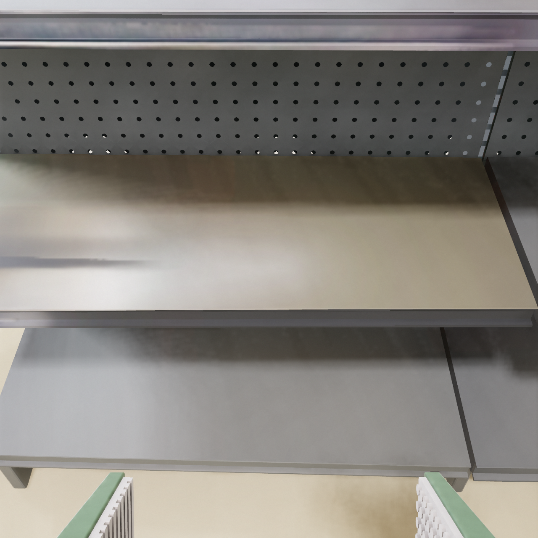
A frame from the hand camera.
Operator: How far is the point at <210, 285> laterally from where the fingertips are? Give it in meters. Return JSON. Positive means right.
Robot: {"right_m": -0.064}
Operator: Using the camera on my hand, how far up or down is the point at <74, 4> from where I point? Give it in meters. Return JSON. Positive means down.
Robot: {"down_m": -0.232}
Operator: For alignment with the point at <74, 4>, is a left correction of the hand required? Return JSON.
Robot: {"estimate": true}
Operator: Along the approach axis only, how far from the fingertips to the point at <74, 4>? Give it in meters. Return JSON.
Robot: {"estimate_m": 0.211}
Operator: What's the fingertip-to-target distance if the target is the point at <328, 310>? Give it in meters. Return JSON.
Robot: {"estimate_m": 0.428}
Operator: With 0.2 metres more along my pointing direction, would I still be short of the point at <210, 285>? Return JSON.
Robot: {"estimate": true}
